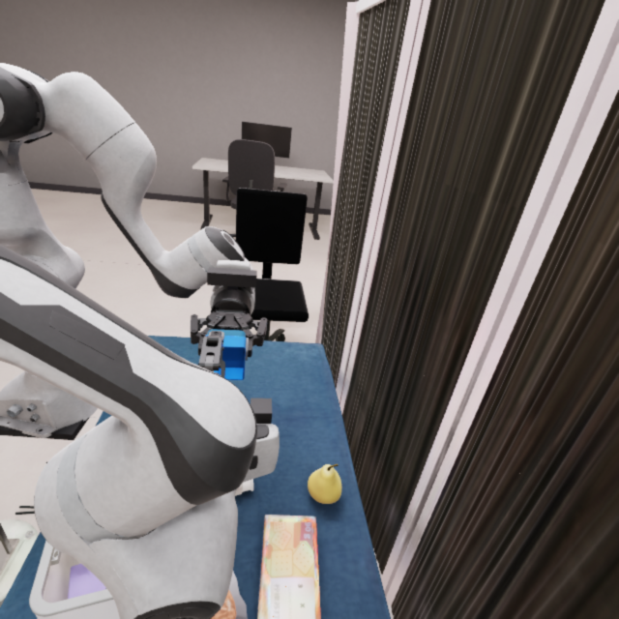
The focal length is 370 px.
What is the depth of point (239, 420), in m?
0.275
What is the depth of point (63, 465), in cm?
27.6
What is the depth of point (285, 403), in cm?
101.1
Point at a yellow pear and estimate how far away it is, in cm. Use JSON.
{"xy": [329, 491], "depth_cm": 72.8}
